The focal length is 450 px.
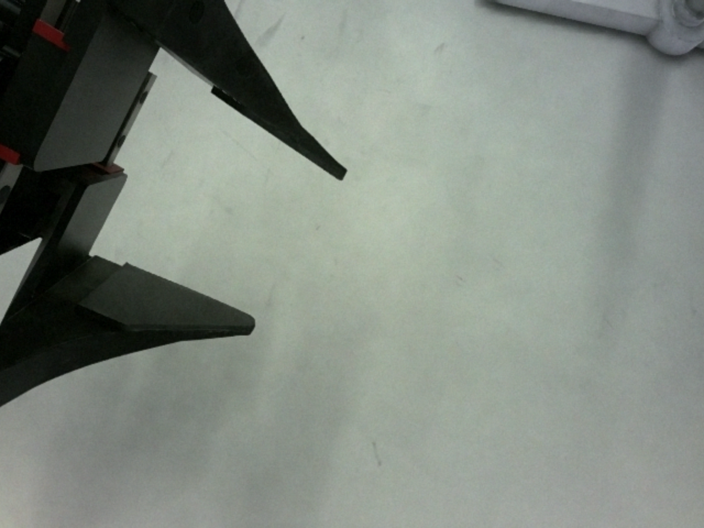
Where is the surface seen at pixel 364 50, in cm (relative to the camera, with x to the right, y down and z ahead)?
(1.1, -18.9, 40.0)

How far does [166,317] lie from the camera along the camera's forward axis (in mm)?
179

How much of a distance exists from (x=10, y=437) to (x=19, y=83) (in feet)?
1.090

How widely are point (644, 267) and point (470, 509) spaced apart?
0.255 meters

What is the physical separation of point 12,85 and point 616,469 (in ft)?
1.474

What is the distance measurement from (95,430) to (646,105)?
1.788ft

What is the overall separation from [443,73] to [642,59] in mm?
196

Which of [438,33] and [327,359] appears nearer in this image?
[327,359]

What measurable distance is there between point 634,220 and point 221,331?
14.86 inches

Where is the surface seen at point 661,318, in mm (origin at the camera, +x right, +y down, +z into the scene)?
(269, 47, 394)

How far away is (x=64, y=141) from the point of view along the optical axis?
0.112 meters

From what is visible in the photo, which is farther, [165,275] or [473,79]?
[473,79]

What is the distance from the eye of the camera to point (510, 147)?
402 mm

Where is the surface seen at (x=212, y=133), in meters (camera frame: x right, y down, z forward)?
(-0.115, -0.108, 0.375)

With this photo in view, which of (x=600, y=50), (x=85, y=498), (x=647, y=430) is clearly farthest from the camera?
(x=600, y=50)

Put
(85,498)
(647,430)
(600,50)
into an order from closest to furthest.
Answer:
(85,498), (647,430), (600,50)

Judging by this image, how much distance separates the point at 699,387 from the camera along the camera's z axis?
38.9cm

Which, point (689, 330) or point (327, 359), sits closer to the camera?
point (327, 359)

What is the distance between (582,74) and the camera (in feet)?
1.378

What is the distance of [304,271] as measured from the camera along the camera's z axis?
367 millimetres

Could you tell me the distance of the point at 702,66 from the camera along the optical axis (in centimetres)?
43.5

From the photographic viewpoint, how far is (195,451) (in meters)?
0.339

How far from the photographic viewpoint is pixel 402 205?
0.384 metres
